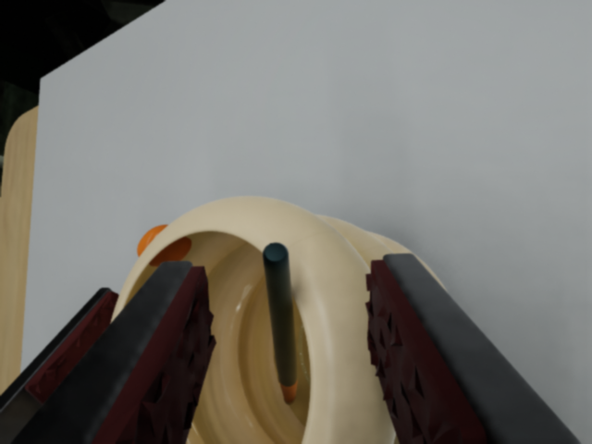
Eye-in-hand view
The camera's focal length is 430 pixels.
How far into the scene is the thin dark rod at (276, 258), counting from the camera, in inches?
3.2 in
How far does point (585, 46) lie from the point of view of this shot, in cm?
17.3 cm
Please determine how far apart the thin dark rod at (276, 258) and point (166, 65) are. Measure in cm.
27.3 cm
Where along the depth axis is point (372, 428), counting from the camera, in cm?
9.6 cm
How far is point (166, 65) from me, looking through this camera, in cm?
30.9 cm
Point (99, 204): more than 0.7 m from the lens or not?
no
